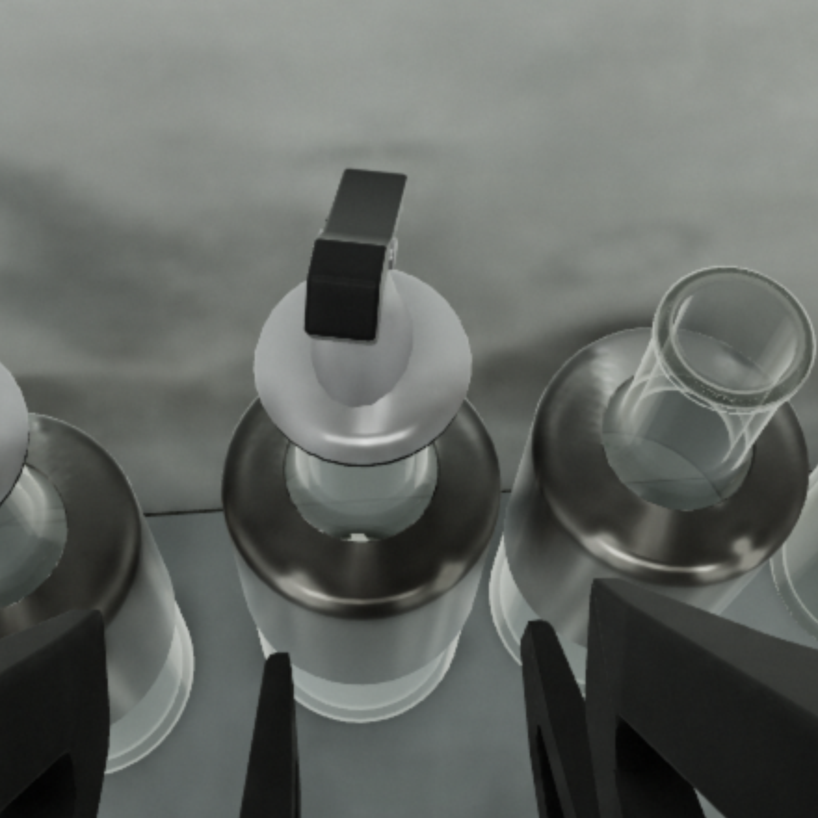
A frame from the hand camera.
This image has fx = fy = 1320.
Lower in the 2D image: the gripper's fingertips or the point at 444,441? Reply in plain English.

The gripper's fingertips are lower in the 2D image.

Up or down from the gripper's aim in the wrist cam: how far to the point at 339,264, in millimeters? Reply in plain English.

In the gripper's frame, the point at 339,264's up/down displacement from the approach line is 24mm up.

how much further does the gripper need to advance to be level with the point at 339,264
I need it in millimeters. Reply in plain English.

Along the tool axis, the point at 339,264 sits beyond the tool tip by 51mm.

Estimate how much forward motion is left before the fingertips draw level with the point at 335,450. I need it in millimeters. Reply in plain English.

The gripper's remaining advance to be level with the point at 335,450 is 71mm.

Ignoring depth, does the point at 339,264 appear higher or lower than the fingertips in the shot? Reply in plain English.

In the shot, the point at 339,264 appears higher than the fingertips.

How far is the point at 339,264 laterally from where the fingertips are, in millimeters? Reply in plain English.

In the left-right direction, the point at 339,264 is displaced from the claw by 2mm left.

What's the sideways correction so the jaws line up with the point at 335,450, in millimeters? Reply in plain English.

Taken left-right from the claw, the point at 335,450 is located 3mm left.

